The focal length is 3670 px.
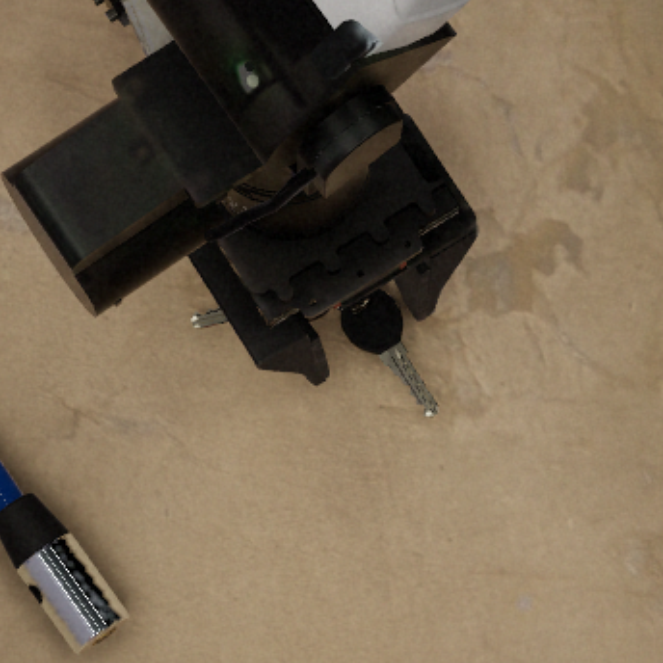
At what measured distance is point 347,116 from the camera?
1.13m

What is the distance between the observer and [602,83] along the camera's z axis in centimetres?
142.1

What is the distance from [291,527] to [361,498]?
0.094 feet

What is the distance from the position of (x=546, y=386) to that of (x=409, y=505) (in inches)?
2.74

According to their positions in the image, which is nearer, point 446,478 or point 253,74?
point 253,74

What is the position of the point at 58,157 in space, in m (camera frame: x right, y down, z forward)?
(-0.088, -0.056, 1.179)

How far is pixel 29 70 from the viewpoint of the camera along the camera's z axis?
142.2 cm

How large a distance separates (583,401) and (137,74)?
290 millimetres

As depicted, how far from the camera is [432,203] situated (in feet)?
4.26

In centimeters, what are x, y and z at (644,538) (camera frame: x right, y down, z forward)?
(11.9, 7.9, 139.1)

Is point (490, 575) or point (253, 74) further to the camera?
point (490, 575)

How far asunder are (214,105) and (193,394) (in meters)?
0.24

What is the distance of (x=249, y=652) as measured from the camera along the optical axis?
138.4 centimetres

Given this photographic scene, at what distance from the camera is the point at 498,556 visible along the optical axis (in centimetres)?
139.0

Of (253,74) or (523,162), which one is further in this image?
(523,162)

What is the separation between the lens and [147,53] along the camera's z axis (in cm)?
131.2

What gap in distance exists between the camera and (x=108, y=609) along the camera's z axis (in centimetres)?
136.4
